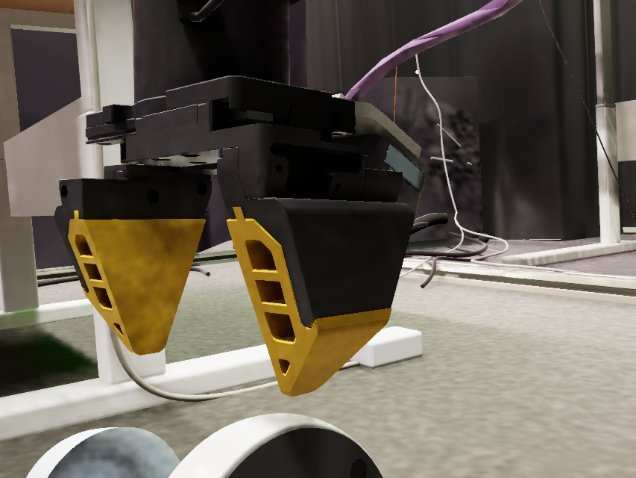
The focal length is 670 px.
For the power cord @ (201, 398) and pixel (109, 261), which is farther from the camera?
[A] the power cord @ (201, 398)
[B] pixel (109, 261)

[A]

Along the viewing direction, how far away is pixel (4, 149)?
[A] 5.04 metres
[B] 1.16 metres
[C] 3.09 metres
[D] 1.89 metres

[B]

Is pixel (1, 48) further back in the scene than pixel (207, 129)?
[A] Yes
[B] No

[A]

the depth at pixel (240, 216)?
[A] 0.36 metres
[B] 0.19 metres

[B]

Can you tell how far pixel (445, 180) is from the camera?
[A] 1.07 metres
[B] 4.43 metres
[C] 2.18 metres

[C]

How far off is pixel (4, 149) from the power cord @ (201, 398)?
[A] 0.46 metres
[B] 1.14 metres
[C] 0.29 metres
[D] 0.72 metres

[D]

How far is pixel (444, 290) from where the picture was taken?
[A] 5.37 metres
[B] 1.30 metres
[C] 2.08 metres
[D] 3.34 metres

[B]

